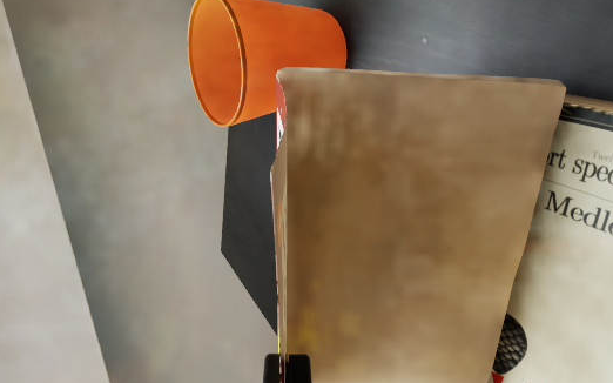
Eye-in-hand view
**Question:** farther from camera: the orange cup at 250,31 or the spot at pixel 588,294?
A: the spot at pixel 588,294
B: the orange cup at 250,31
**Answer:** B

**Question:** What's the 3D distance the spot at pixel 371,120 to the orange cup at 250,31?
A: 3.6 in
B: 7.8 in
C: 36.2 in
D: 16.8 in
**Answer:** A

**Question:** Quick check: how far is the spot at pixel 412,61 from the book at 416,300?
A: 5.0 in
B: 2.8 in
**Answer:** A

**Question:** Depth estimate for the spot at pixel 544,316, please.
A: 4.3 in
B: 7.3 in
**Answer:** B

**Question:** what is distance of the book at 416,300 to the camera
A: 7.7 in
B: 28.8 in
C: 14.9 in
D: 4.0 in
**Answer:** A

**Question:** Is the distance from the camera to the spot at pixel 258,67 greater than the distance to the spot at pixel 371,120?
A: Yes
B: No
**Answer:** A

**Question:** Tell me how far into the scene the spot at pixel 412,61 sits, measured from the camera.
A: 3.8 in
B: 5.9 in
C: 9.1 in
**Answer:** C

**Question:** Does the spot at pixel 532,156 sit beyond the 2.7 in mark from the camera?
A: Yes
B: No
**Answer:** A

